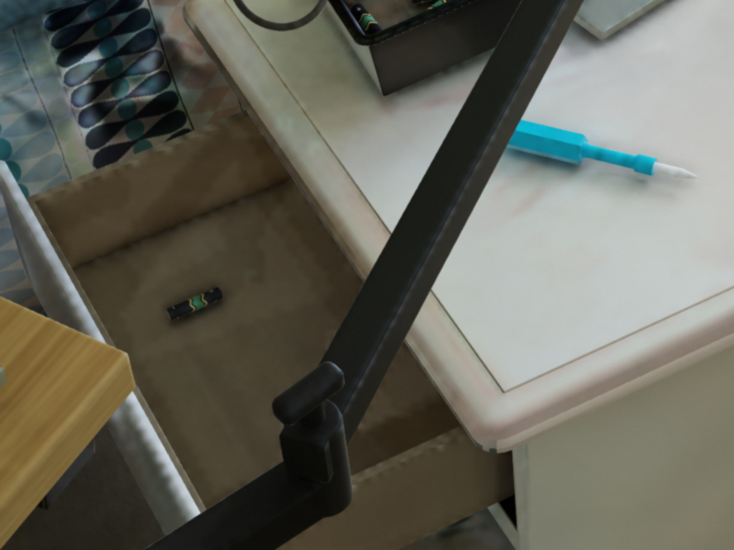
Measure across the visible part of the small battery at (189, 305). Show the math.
Physical size ≈ 4.4 cm
Edges: (167, 315), (222, 291)
Size in pixels = √((222 − 167)² + (315 − 291)²) = 60 px
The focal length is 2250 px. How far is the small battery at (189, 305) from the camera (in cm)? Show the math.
Depth = focal length × physical size / size in pixels = 2250 × 4.4 / 60 = 165.0 cm
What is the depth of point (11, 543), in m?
2.176
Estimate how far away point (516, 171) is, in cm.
152.4
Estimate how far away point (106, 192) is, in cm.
167.7
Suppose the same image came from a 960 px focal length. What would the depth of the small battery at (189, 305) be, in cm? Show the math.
Depth = focal length × physical size / size in pixels = 960 × 4.4 / 60 = 70.4 cm
